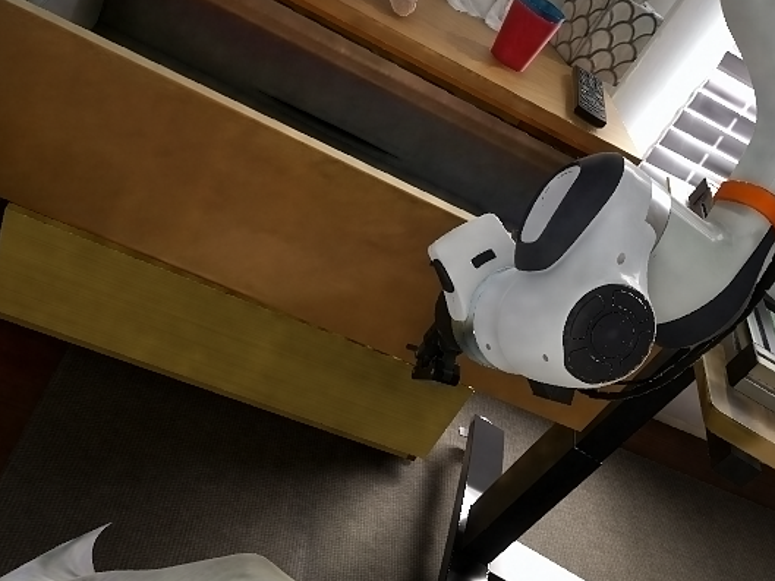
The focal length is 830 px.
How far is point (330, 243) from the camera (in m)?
0.887
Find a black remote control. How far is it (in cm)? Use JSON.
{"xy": [594, 110], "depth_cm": 116.6}
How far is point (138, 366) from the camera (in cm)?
144.5
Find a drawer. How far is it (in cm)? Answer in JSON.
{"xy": [205, 161], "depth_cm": 82.5}
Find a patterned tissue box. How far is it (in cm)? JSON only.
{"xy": [617, 19], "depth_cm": 132.3}
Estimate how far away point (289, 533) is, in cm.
134.0
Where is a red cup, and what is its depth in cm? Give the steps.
Location: (519, 44)
Opposite edges: (503, 64), (536, 14)
Apparent span = √((536 − 503)² + (64 − 14)²) = 60 px
Actual span ≈ 8.1 cm
Distance = focal length × actual span ÷ apparent span = 830 × 8.1 ÷ 60 = 112.0 cm
